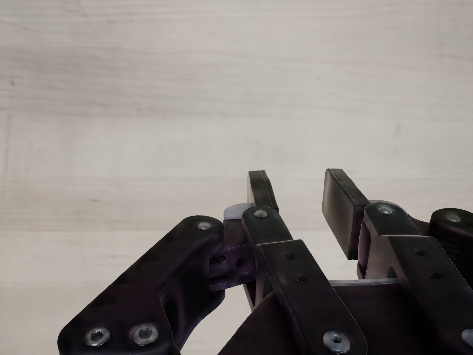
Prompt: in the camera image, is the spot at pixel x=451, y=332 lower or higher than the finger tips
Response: Lower

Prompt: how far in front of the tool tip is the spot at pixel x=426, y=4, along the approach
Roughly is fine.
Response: 10 cm

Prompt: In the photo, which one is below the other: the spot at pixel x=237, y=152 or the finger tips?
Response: The finger tips

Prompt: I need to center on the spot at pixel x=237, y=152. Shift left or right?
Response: Left

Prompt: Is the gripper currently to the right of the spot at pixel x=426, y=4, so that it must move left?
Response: No

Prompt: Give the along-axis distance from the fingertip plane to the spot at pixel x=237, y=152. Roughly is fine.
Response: 10 cm

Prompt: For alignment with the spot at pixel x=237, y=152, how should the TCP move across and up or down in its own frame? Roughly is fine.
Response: Left 2 cm, then down 2 cm

